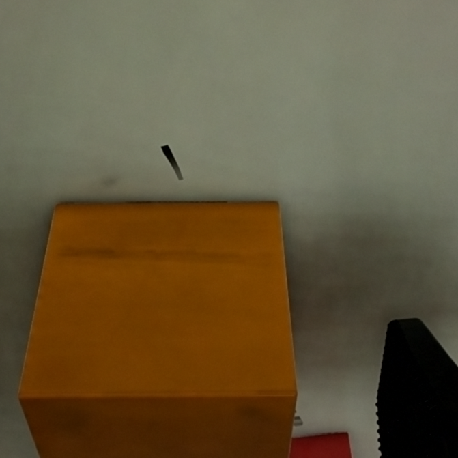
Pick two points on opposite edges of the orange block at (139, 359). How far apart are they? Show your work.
Real size: about 4.0 cm
Edges: (24, 360), (294, 358)
Size in pixels = sqrt((294 - 24)^2 + (360 - 358)^2) = 270 px
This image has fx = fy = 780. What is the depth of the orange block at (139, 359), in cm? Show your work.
Distance = focal length * real size / size in pixels = 780 * 4.0 / 270 = 11.6 cm
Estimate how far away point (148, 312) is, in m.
0.12
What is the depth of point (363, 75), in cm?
12.0
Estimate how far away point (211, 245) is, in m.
0.13
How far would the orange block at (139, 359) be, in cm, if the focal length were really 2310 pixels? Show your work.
Distance = focal length * real size / size in pixels = 2310 * 4.0 / 270 = 34.2 cm
